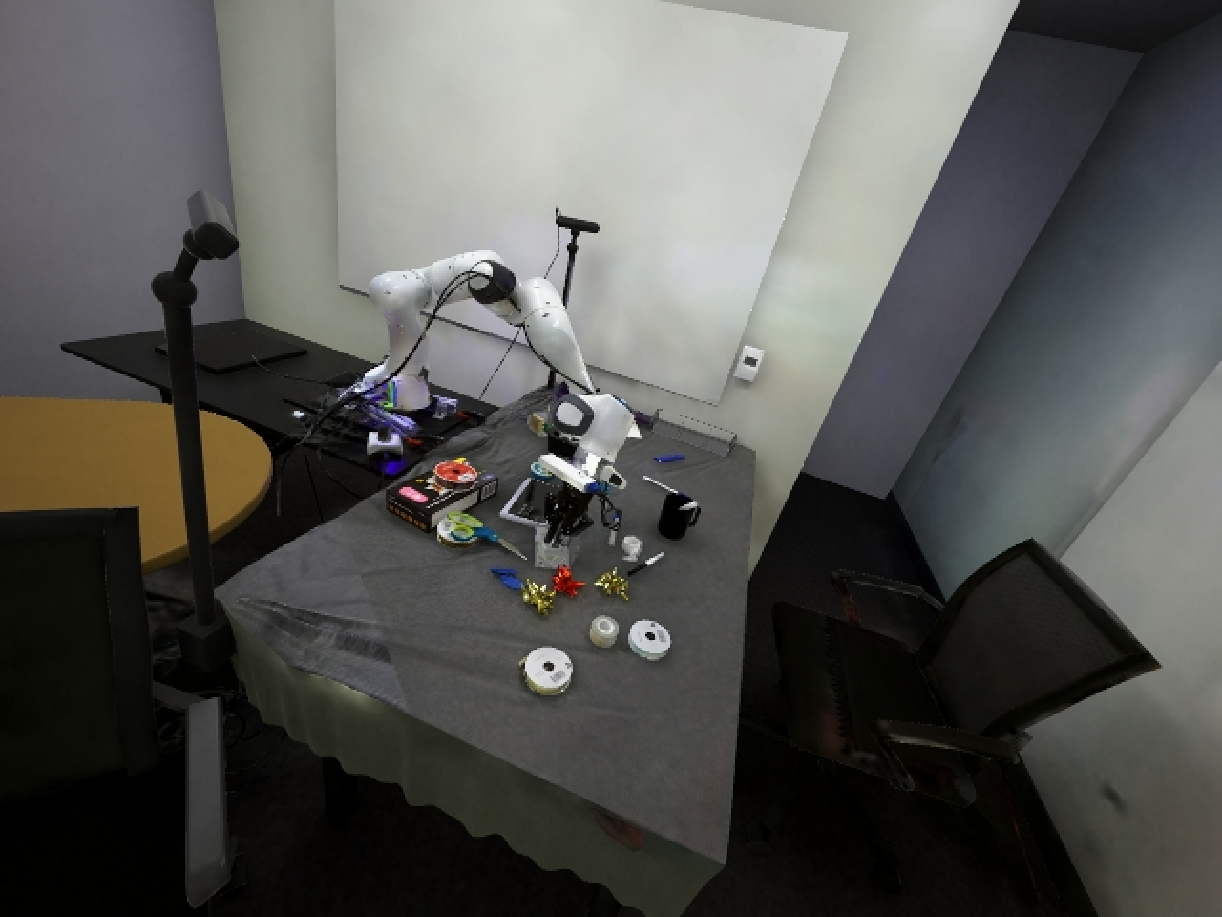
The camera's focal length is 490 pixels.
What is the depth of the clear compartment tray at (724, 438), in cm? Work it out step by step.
Real size ≈ 33.3 cm
Edges: (651, 418), (734, 446)
Apparent size = sqrt((734 - 651)^2 + (446 - 418)^2) = 88 px
Distance from the camera = focal length * real size / apparent size = 490 * 33.3 / 88 = 185.4 cm
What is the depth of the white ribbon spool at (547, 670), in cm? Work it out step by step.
Real size ≈ 8.3 cm
Edges: (537, 649), (558, 693)
Apparent size = sqrt((558 - 537)^2 + (693 - 649)^2) = 49 px
Distance from the camera = focal length * real size / apparent size = 490 * 8.3 / 49 = 83.0 cm
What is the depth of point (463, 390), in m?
2.316
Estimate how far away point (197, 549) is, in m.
0.743
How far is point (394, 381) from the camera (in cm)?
142.5
